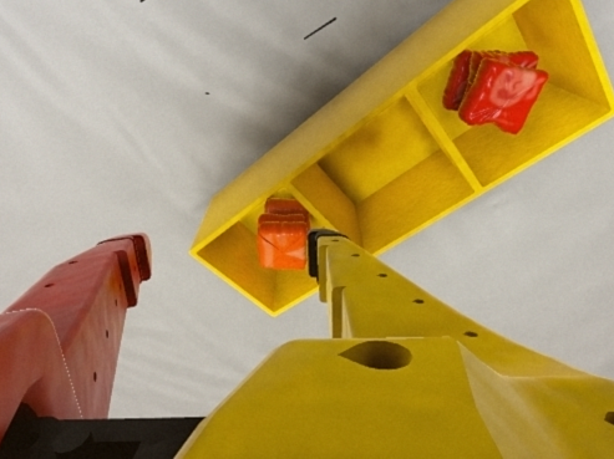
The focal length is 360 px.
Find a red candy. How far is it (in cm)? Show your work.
Location: (506, 91)
Edges: (473, 82), (530, 109)
Span in the image = sqrt((530 - 473)^2 + (109 - 82)^2) = 63 px
Real span ≈ 2.0 cm
Distance = focal length * real span / span in the image = 360 * 2.0 / 63 = 11.4 cm
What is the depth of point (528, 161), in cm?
11.6
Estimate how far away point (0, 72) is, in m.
0.14
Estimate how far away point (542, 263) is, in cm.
19.4
